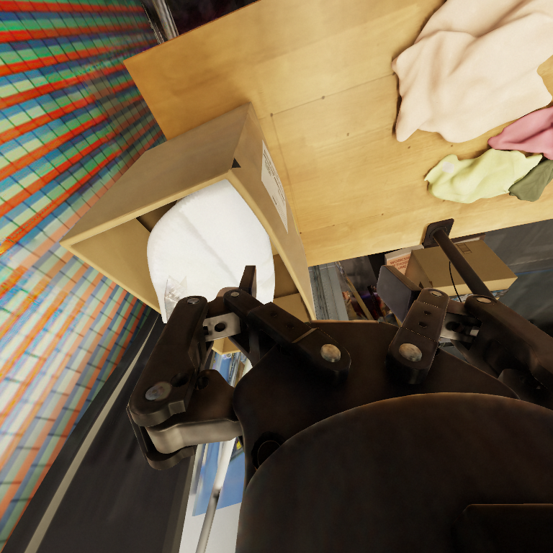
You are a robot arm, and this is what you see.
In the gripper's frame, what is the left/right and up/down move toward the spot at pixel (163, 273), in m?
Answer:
You'd move 0.199 m left and 0.078 m down.
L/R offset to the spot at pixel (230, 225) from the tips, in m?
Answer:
0.089 m left or so.
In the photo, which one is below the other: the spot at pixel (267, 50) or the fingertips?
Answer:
The fingertips appear below the spot at pixel (267, 50) in the photo.
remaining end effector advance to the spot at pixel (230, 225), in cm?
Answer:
Looks like 14.8 cm.
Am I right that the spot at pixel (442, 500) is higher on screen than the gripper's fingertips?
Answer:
No.
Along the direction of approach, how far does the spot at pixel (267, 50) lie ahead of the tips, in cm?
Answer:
Estimated 35.6 cm.
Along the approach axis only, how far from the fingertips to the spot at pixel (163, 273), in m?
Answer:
Estimated 0.160 m.
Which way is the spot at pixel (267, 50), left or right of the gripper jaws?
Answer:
I'm going with left.
